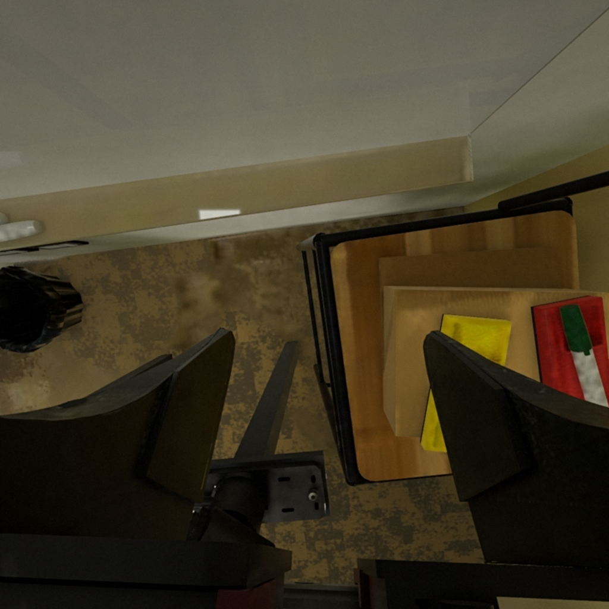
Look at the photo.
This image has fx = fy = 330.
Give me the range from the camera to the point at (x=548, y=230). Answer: approximately 402 mm
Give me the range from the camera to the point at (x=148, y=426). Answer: approximately 86 mm
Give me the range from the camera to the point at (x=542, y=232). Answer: approximately 403 mm
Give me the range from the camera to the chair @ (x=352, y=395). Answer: approximately 437 mm
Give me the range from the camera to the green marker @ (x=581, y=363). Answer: approximately 310 mm
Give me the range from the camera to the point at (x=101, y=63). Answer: approximately 185 mm
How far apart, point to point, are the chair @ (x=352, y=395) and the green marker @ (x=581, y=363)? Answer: approximately 243 mm
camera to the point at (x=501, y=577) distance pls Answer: approximately 65 mm
